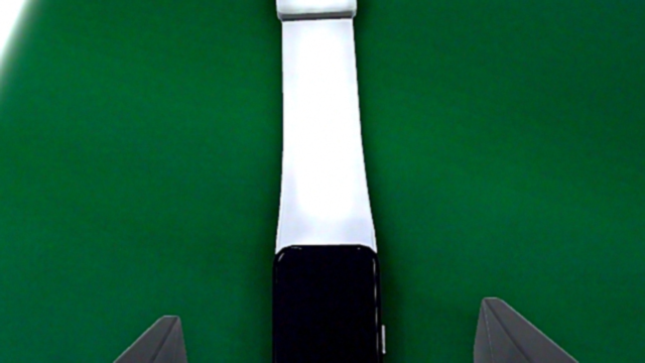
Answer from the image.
The end effector points straight at the spot at pixel (527, 117) after shifting 50 mm right and 10 mm up.
Along where the gripper points, the separation between its tips and the spot at pixel (527, 117) is 64 mm.
I need to move sideways to line up with the spot at pixel (626, 101), and the move is 76 mm right.
The lateral shift required before the jaws line up with the spot at pixel (163, 47) is 42 mm left.
The vertical component of the spot at pixel (163, 47)'s offset from the gripper axis, in the wrist image, is 23 mm up.
Projected onto the approach axis, the distance from the fingertips to the spot at pixel (626, 101) comes to 67 mm.
